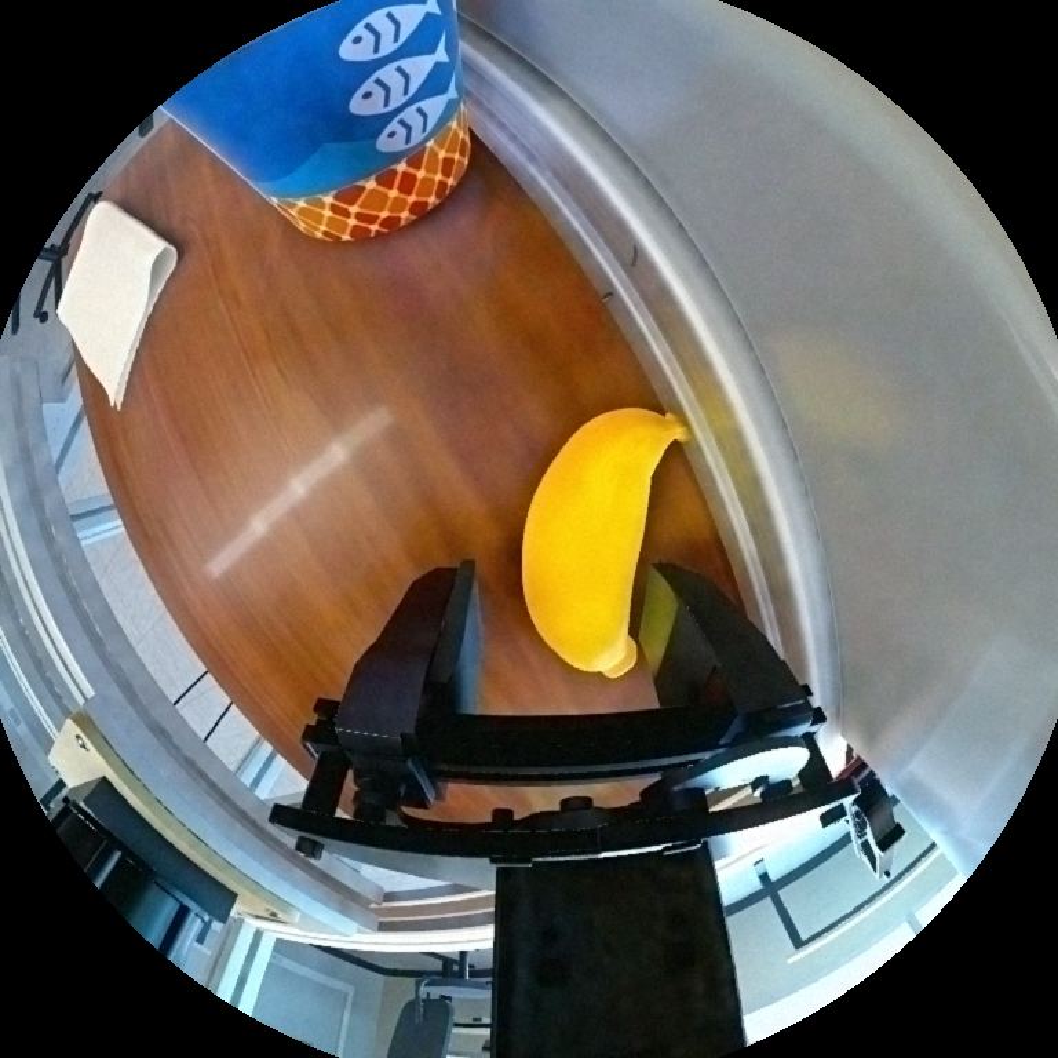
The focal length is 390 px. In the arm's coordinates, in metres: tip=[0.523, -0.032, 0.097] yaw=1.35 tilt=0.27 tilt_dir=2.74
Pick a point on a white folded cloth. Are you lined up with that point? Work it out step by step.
White folded cloth: pixel (113, 390)
Where the gripper would land: (557, 574)
Error right in the image ≈ -0.180 m
Error up in the image ≈ 0.075 m
Image right, in the arm's axes = (cos(yaw), sin(yaw)) = (cos(1.35), sin(1.35)) = (0.219, 0.976)
Image up, in the arm's axes = (-sin(yaw), cos(yaw)) = (-0.976, 0.219)
Move = error right × image right + error up × image up = -0.180 × (0.219, 0.976) + 0.075 × (-0.976, 0.219) = (-0.113, -0.159) m
New position = tip + move = (0.523, -0.032) + (-0.113, -0.159) = (0.410, -0.191) m
Length of the move = √((-0.113)² + (-0.159)²) = 0.195 m
Lined up (within 0.02 m)? 0.195 ≥ 0.02, so no
